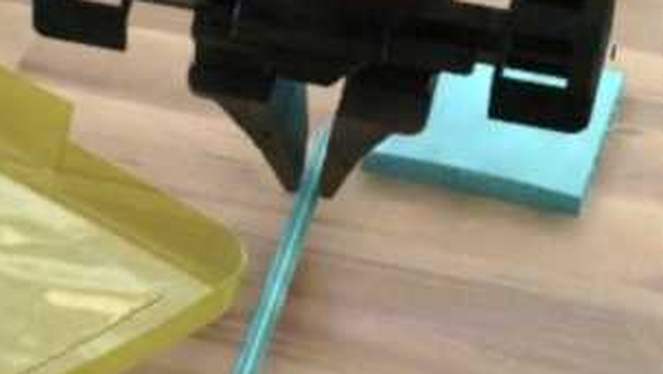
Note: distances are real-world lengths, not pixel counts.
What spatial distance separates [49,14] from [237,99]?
66 millimetres

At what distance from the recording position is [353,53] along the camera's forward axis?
1513 mm

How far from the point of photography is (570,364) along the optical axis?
1567 mm

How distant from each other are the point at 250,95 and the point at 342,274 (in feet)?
0.283

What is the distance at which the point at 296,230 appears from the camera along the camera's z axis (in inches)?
62.07

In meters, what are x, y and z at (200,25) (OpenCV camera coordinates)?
(-0.042, -0.051, 1.531)

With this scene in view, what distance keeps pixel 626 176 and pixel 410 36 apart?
0.145m

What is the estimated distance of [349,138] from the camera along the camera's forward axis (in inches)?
60.94

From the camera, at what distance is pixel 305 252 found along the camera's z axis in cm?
160.2

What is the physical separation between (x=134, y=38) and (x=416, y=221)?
13.6 cm

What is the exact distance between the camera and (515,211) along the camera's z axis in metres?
1.631

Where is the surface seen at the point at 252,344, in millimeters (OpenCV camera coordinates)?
(-25, 50, 1526)

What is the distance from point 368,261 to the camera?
5.255 feet

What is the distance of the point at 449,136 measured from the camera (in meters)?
1.642

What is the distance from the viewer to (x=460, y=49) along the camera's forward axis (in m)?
1.530

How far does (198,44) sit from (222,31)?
11mm

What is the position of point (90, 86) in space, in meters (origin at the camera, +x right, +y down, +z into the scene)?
(-0.083, -0.035, 1.667)
